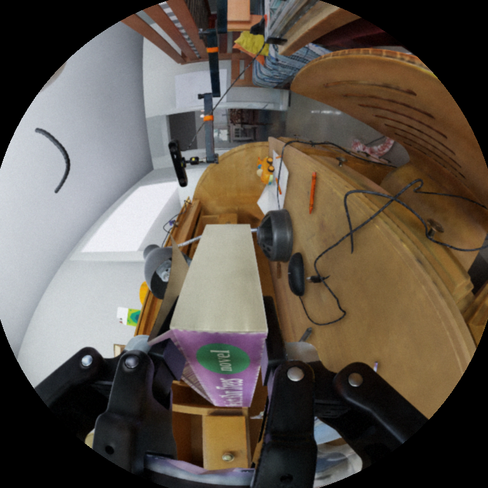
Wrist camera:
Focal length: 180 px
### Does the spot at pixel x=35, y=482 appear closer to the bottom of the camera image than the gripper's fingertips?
Yes.

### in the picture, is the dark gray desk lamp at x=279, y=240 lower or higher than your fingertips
The dark gray desk lamp at x=279, y=240 is higher in the picture.

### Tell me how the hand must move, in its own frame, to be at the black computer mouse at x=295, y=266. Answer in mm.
In the end effector's own frame, reaching the black computer mouse at x=295, y=266 takes a move of 130 mm to the right, 131 mm down and 282 mm forward.

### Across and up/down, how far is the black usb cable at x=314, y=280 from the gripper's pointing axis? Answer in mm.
The alignment correction needed for the black usb cable at x=314, y=280 in the gripper's own frame is 140 mm to the right and 112 mm down.

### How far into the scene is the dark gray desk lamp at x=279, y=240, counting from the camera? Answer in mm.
It's 477 mm away.

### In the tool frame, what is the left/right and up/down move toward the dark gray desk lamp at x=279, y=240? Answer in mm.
To center the dark gray desk lamp at x=279, y=240 on the tool axis, the gripper moves 108 mm to the right and 102 mm down.

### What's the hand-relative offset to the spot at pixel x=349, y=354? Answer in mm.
Should be 163 mm to the right, 157 mm down and 51 mm forward.

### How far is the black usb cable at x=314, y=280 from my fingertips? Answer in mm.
263 mm in a straight line.

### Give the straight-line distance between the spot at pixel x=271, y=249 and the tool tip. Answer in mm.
It measures 421 mm.

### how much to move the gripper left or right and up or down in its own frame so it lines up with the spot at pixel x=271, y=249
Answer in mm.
To line the gripper up with the spot at pixel x=271, y=249 in its own frame, it should move 86 mm to the right and 133 mm down.

